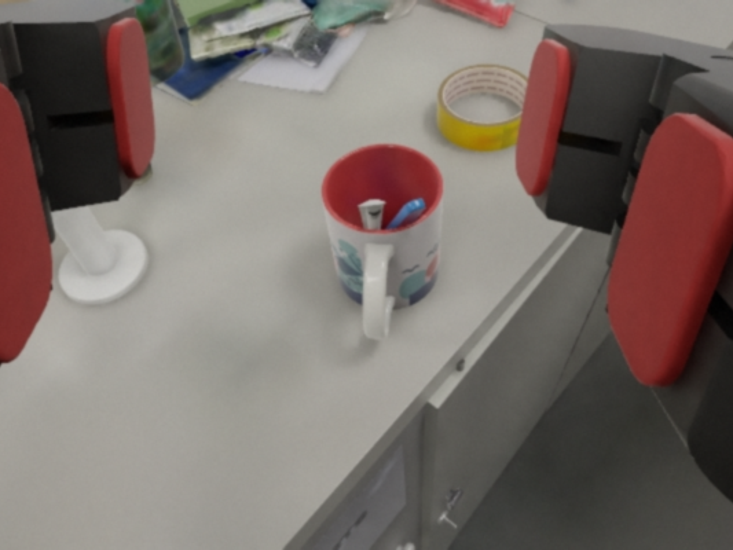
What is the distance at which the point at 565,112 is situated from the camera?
13.0 cm

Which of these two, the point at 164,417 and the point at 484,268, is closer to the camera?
the point at 164,417

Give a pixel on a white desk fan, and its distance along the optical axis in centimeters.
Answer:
(92,275), 48.2 centimeters

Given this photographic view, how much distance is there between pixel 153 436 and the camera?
1.345ft

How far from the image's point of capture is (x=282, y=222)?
0.513 metres

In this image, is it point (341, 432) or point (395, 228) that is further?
point (341, 432)

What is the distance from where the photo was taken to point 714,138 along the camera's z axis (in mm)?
71

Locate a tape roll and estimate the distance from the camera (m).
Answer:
(449, 88), 0.563 m

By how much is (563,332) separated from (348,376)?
18.07 inches

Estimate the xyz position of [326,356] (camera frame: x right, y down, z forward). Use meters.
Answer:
(-0.029, 0.059, 0.436)

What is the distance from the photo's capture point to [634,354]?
0.086m

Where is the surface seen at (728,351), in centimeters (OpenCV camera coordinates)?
(4.0, 0.8, 6.8)

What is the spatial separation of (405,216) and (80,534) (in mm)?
286

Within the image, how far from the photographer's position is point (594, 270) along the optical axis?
28.66 inches

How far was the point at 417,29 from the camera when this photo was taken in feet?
2.153

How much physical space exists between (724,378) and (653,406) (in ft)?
4.397

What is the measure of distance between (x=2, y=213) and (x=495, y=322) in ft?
1.413

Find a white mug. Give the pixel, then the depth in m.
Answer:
(400, 282), 0.424 m

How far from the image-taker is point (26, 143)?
0.085 metres

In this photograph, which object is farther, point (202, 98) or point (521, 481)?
point (521, 481)

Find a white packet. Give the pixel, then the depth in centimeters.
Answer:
[230, 26], 63.7 centimeters
